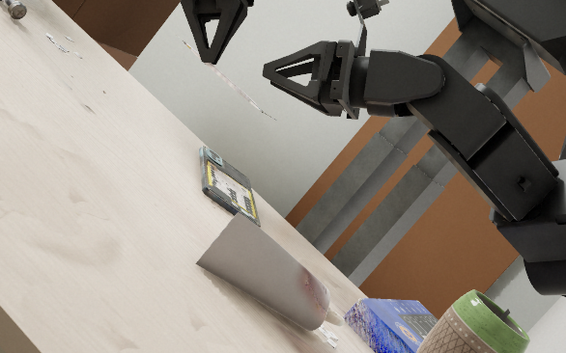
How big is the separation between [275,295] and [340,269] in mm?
773

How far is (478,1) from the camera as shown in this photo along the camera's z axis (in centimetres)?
127.8

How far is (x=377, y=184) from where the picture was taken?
1.488m

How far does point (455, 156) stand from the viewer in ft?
2.779

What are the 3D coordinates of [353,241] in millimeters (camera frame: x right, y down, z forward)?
(124, 114, 1432)

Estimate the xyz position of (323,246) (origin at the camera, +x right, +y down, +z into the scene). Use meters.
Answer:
(0.074, 0.129, 1.511)

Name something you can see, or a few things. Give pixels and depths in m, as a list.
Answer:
- brown textured container [453,347]: 0.627 m
- grey glue tube [285,275]: 0.669 m
- opened smartphone [214,177]: 0.892 m

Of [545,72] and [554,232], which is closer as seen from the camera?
[554,232]

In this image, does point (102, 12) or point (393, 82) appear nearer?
point (393, 82)

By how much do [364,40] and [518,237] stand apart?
28.4 cm

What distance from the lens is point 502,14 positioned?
1251 millimetres

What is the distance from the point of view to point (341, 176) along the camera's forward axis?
1467 millimetres

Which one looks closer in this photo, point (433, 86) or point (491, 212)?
point (433, 86)

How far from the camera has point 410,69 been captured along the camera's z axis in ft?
2.778

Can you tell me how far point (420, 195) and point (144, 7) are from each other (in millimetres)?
1701

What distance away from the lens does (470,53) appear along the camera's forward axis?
1400 mm

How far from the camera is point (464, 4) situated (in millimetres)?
1365

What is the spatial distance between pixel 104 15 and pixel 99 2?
0.079 meters
